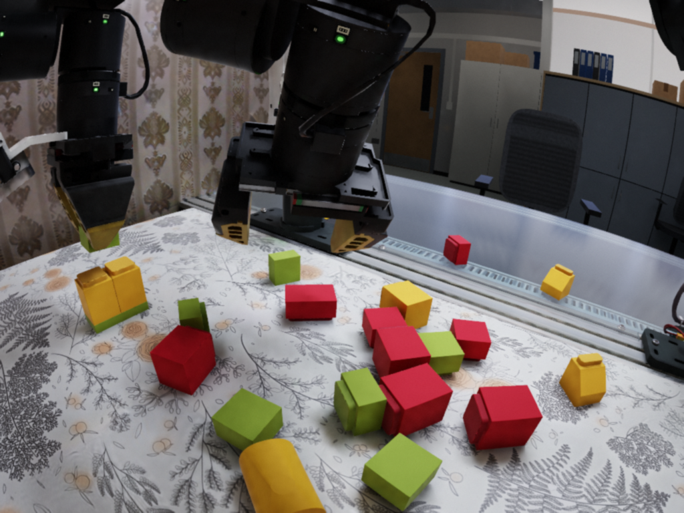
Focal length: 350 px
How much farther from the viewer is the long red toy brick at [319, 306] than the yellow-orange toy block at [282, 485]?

Around 177 millimeters deeper.

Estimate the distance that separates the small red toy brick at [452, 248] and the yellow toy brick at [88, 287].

Best guess: 430 millimeters.

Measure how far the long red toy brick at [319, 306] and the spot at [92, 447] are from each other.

I get 227 millimeters.

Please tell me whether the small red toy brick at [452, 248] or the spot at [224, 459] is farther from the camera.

The small red toy brick at [452, 248] is farther.

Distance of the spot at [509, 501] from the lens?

Close to 157 millimeters.

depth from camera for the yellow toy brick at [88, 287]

256 millimeters from the camera.

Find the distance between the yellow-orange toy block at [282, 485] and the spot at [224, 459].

My estimate is 61 millimeters.

